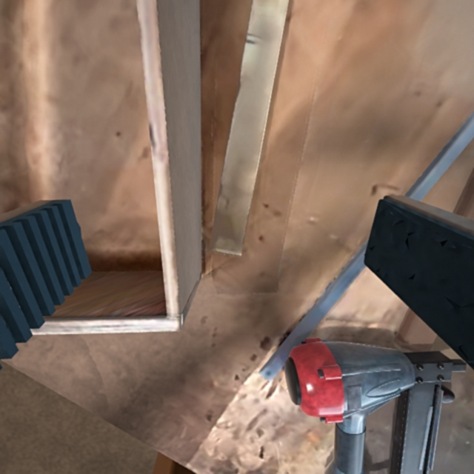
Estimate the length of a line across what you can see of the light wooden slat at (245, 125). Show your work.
Physical span ≈ 5.0 cm
Opposite edges: (231, 122), (264, 129)
Apparent span = √((264 - 231)² + (129 - 122)²) = 34 px
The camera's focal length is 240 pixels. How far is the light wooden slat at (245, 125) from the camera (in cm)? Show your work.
Depth = focal length × physical span / apparent span = 240 × 5.0 / 34 = 35.3 cm
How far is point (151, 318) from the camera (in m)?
0.21
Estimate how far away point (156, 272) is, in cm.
37.6
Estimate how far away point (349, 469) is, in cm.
37.4
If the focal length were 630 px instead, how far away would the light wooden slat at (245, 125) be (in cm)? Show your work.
Depth = focal length × physical span / apparent span = 630 × 5.0 / 34 = 92.6 cm
